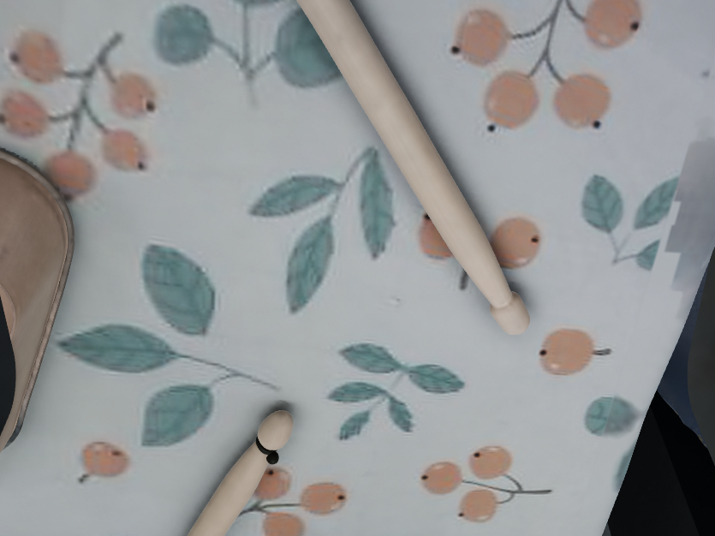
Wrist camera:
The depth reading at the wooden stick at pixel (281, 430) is 460 mm.
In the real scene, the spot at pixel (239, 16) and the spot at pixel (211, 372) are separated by 165 mm, point to point.
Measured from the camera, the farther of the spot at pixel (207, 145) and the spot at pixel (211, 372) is the spot at pixel (211, 372).
